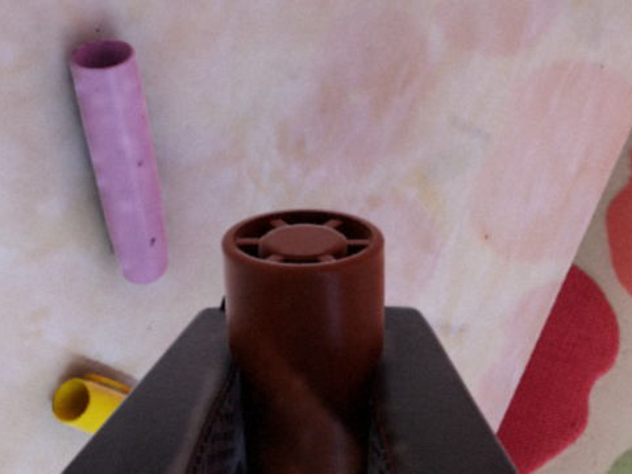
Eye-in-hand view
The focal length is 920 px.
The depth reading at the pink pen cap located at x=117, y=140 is 7.6 inches.
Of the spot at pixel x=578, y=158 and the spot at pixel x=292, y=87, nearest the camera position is the spot at pixel x=292, y=87.
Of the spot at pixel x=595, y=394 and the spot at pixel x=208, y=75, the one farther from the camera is the spot at pixel x=595, y=394.
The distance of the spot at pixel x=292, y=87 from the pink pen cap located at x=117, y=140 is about 3.3 inches.
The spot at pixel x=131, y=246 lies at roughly 8.3 inches from the camera.
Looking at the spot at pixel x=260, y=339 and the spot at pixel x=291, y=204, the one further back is the spot at pixel x=291, y=204.
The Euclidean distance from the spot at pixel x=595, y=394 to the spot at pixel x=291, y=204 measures 19.1 inches.
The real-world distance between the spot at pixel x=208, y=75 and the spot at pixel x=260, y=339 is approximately 6.8 inches.
